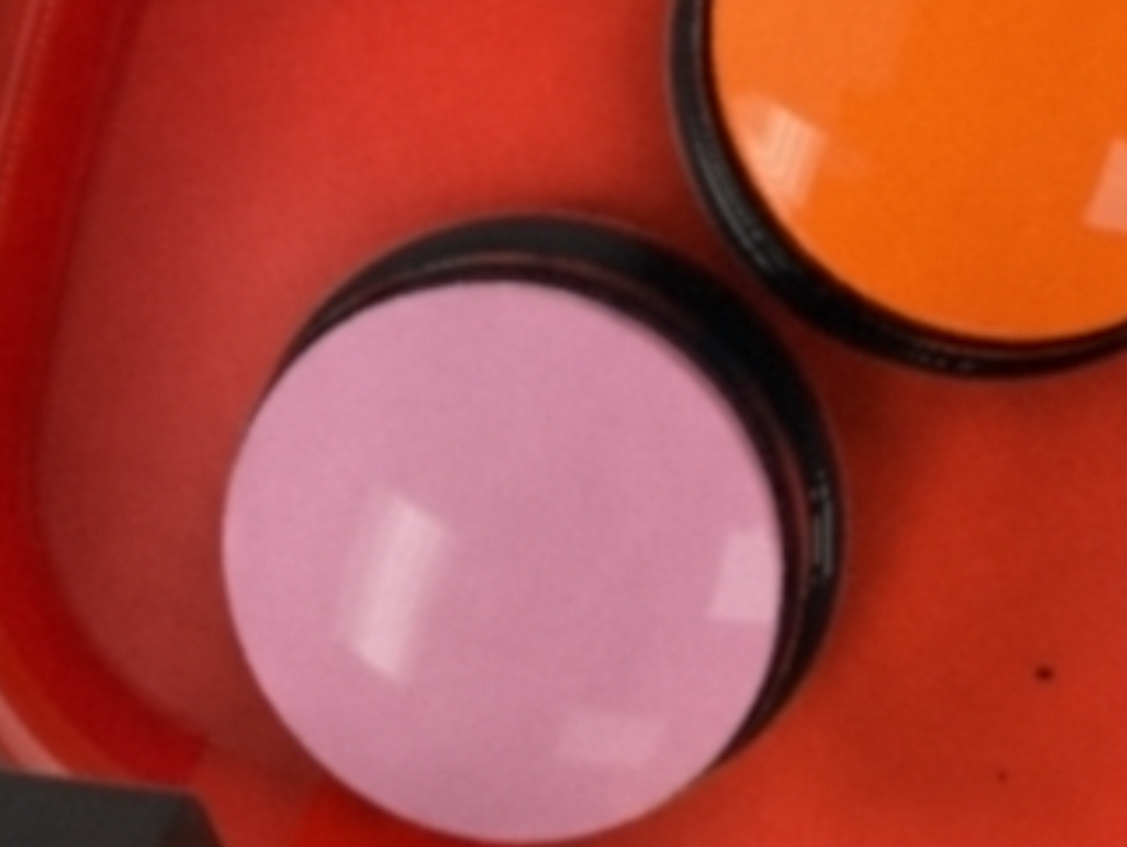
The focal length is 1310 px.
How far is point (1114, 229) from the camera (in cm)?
14.2
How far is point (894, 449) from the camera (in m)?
0.183
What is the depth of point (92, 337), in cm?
18.8
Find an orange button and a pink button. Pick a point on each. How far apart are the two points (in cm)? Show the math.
Orange button: at (904, 75), depth: about 14.0 cm
Pink button: at (530, 460), depth: about 14.7 cm
Offset in the image plane: about 6.0 cm
Depth offset = 14.7 - 14.0 = 0.7 cm
Distance = sqrt(offset in the image plane^2 + depth offset^2) = sqrt(6.0^2 + 0.7^2) = 6.0 cm
